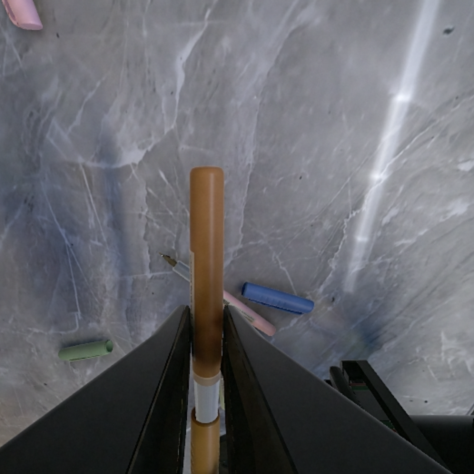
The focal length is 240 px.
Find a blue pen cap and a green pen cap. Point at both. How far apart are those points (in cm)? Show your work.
Blue pen cap: pixel (290, 306), depth ≈ 20.3 cm
Green pen cap: pixel (93, 349), depth ≈ 25.2 cm
Gap across the image ≈ 19.3 cm
Depth gap = 25.2 - 20.3 = 4.9 cm
Total distance = sqrt(gap across the image^2 + depth gap^2) = sqrt(19.3^2 + 4.9^2) = 19.9 cm
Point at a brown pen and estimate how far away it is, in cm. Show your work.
Location: (202, 300)
Edges: (189, 294), (223, 294)
Size in the image = 223 - 189 = 34 px
Real size ≈ 1.1 cm
Distance from the camera = focal length * real size / size in the image = 240 * 1.1 / 34 = 7.8 cm
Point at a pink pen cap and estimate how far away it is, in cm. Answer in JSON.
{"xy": [20, 14], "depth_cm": 14.0}
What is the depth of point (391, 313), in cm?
21.2
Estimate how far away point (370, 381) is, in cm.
12.7
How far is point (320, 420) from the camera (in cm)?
3.4
